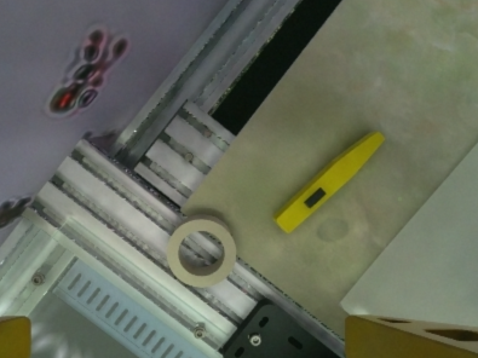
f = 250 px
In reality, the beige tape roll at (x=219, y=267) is six centimetres wide.
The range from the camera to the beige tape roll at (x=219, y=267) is twenty-two centimetres.
